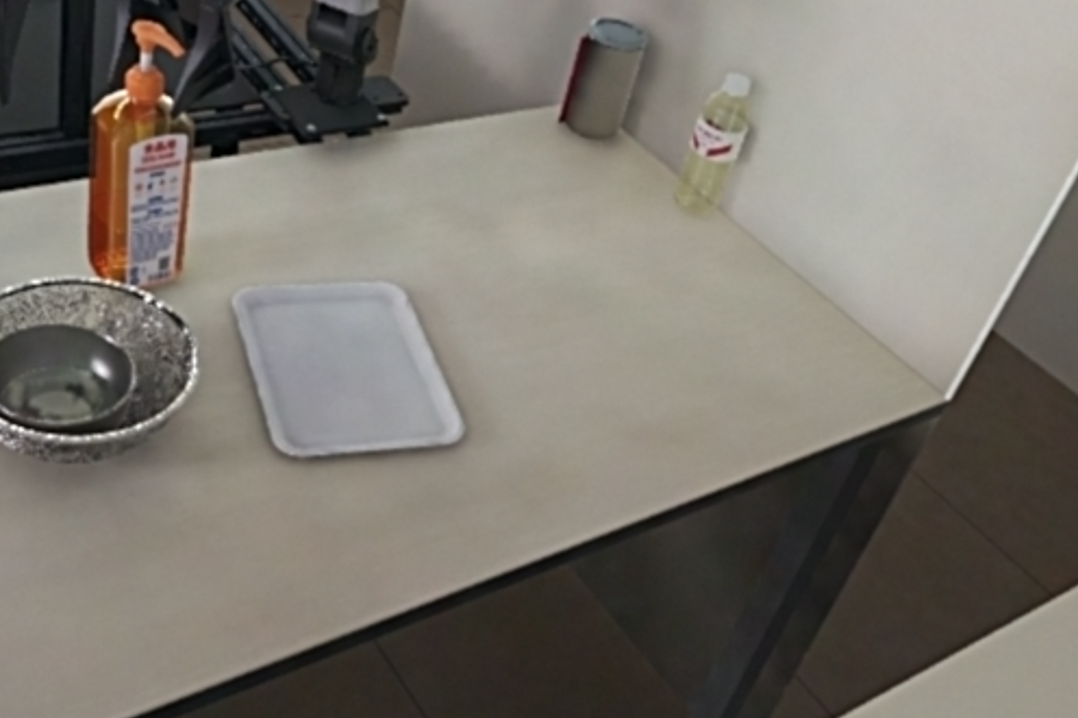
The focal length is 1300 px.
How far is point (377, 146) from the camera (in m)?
1.699
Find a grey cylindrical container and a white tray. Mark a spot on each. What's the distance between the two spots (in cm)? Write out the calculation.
Grey cylindrical container: at (596, 120), depth ~ 180.0 cm
White tray: at (331, 368), depth ~ 132.7 cm
Offset across the image ~ 45.8 cm
Depth offset = 180.0 - 132.7 = 47.3 cm
Straight-line distance = sqrt(offset across the image**2 + depth offset**2) = sqrt(45.8**2 + 47.3**2) = 65.8 cm
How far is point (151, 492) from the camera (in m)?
1.153
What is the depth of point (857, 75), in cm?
151.1
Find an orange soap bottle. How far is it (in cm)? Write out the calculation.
Location: (157, 159)
Edges: (89, 151), (191, 159)
Span in pixels = sqrt((191 - 89)**2 + (159 - 151)**2) = 102 px
Actual span ~ 10.0 cm
Distance = focal length * actual span / span in pixels = 1300 * 10.0 / 102 = 127.5 cm
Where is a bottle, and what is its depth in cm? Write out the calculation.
Location: (698, 199)
Edges: (688, 213), (741, 76)
Span in pixels = sqrt((741 - 688)**2 + (213 - 76)**2) = 147 px
Actual span ~ 19.4 cm
Distance = focal length * actual span / span in pixels = 1300 * 19.4 / 147 = 171.6 cm
